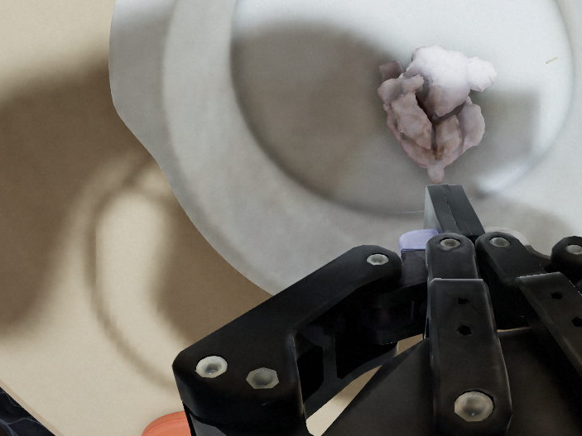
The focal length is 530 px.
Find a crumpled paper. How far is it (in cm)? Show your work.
Location: (440, 112)
Endpoints: (395, 137), (480, 58)
Apparent span = √((480 - 395)² + (137 - 58)²) = 116 px
True span ≈ 5.6 cm
Depth = focal length · true span / apparent span = 530 · 5.6 / 116 = 25.6 cm
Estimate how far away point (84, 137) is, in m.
0.28
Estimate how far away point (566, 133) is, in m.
0.26
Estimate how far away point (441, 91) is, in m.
0.24
